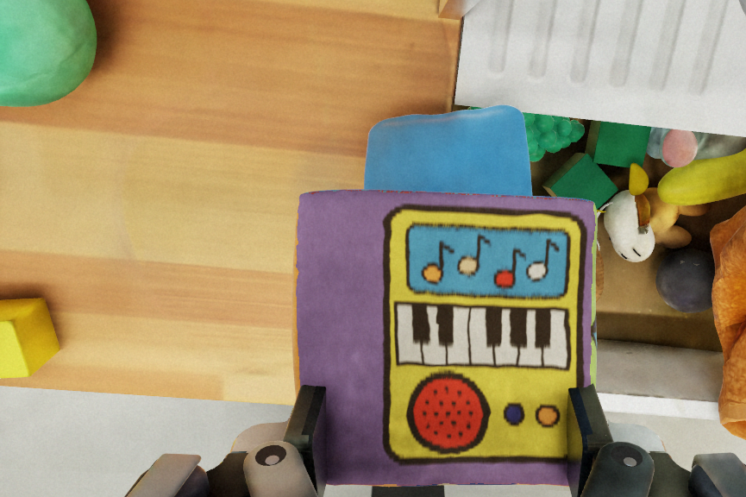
Prompt: Within 4 cm, is the end effector aimed at the green block @ column 583, row 184? True or false?
Response: false

Prompt: What is the depth gap between the gripper fingertips and the green block @ column 583, row 184, along the approach direction only?
Response: 20.9 cm

Prompt: whats the distance gripper tips -> the small toy @ column 625, row 223
Response: 22.3 cm

Prompt: State whether the dark grey round toy @ column 686, row 273 appears left or right of the gripper.
Response: right

